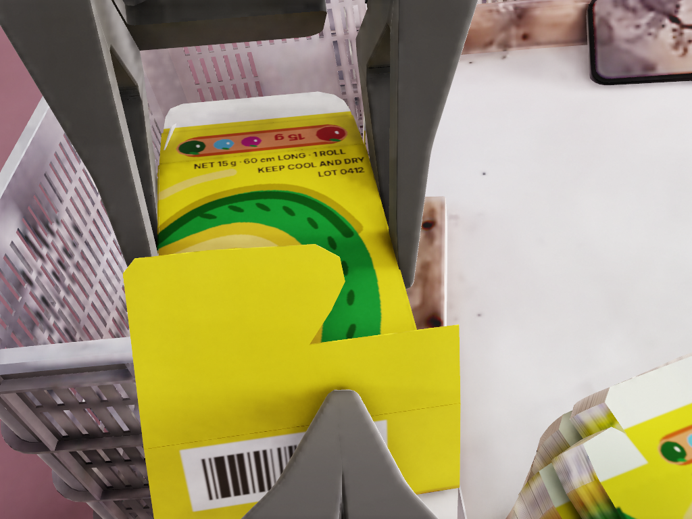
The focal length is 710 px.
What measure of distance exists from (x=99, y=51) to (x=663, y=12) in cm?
50.4

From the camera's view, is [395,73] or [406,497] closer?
[406,497]

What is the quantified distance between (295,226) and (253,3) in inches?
2.41

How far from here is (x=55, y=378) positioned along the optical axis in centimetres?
48.3

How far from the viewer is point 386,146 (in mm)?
183

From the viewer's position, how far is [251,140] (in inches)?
7.61

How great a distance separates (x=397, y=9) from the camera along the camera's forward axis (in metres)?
0.14

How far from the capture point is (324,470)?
83 mm

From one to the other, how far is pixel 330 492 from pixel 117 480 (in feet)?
1.91

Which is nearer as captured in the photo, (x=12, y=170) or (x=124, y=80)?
(x=124, y=80)

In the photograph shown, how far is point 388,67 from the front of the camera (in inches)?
7.48

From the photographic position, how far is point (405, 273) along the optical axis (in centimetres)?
16.4

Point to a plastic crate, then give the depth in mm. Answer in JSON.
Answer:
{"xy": [43, 397], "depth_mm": 507}

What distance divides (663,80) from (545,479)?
1.290 feet

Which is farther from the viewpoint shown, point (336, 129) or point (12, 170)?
point (12, 170)

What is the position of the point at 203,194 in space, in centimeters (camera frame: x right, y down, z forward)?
(-3.6, -1.6, 17.8)

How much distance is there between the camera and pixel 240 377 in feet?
0.37

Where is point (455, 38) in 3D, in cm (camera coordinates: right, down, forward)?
(2.3, -4.6, 14.7)
